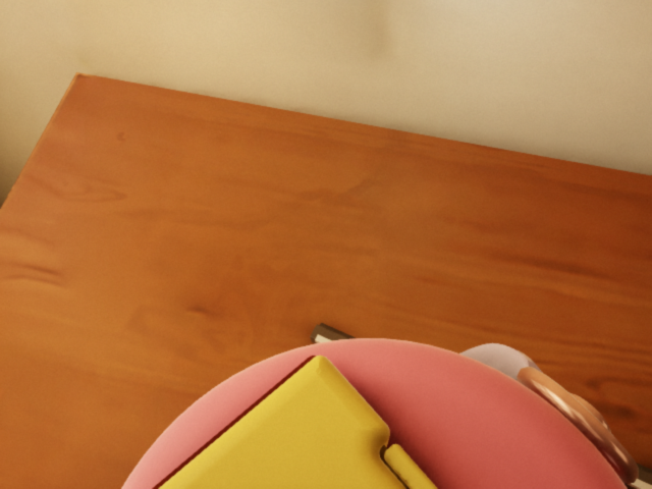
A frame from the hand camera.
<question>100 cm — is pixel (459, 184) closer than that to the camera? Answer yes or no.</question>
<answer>Yes.</answer>
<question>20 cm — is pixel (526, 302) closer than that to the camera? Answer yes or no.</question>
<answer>No.</answer>
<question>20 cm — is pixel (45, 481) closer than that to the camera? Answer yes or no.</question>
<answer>No.</answer>
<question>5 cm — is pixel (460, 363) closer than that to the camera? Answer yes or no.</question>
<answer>No.</answer>
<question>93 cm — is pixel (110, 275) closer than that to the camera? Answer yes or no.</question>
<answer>Yes.</answer>
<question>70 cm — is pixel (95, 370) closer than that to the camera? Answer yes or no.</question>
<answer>Yes.</answer>
